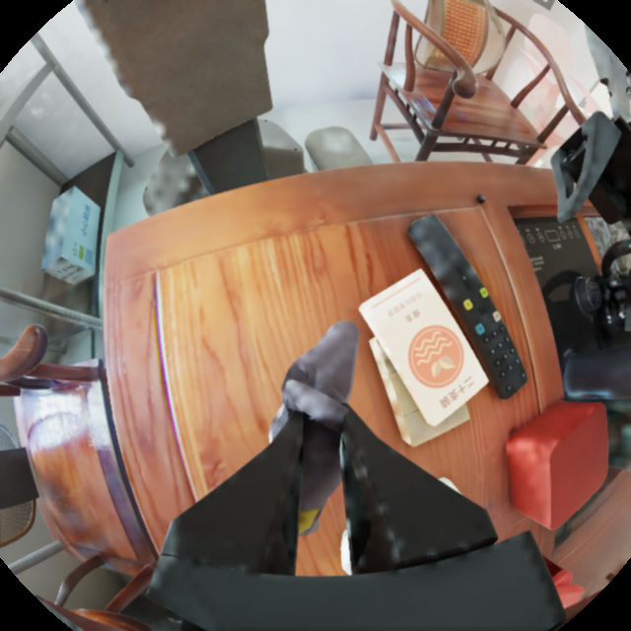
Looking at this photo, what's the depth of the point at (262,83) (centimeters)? approximately 26.8 centimetres
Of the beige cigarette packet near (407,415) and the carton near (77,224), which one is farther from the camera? the carton
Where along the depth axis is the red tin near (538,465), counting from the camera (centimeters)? approximately 14.4 centimetres
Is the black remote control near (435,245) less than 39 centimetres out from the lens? yes
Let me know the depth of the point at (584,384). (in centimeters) approximately 19.1 centimetres
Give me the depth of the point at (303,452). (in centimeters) approximately 9.8 centimetres
